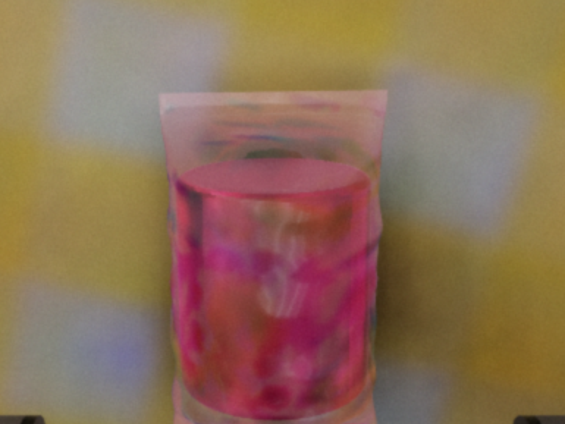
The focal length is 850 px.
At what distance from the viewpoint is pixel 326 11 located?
14.4 cm

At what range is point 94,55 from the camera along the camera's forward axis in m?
0.144

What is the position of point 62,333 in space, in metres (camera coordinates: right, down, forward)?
(-0.041, 0.023, 0.157)

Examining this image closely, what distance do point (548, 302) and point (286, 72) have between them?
6.4 centimetres

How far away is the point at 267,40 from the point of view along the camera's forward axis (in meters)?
0.145

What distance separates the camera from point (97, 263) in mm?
154

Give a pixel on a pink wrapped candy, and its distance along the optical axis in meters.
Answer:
[267, 175], 0.120 meters

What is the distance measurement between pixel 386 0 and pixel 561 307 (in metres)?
0.065

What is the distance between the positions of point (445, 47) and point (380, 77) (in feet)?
0.039

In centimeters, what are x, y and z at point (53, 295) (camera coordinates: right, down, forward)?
(-4.2, 1.5, 15.5)

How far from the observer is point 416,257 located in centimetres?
15.5

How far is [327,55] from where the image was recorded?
0.146m

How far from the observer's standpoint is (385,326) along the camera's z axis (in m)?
0.158

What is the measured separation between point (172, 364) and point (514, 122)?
3.00 inches

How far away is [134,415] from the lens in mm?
161
